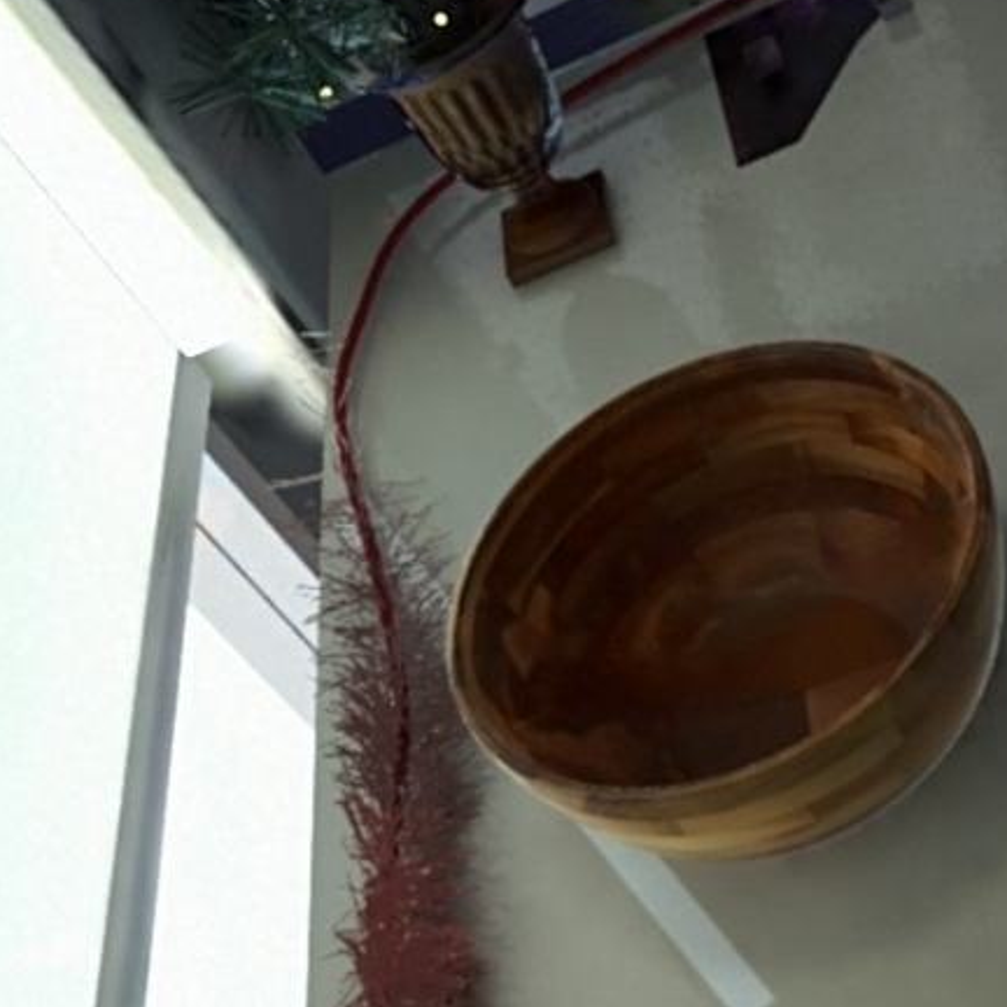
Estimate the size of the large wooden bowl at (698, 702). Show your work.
Real size: about 29.4 cm
Edge pixels: (548, 801), (953, 396)
Size in the image = sqrt((953 - 548)^2 + (801 - 396)^2) = 573 px
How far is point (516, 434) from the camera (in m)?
1.283
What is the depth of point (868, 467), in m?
1.028
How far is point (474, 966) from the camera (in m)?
0.997
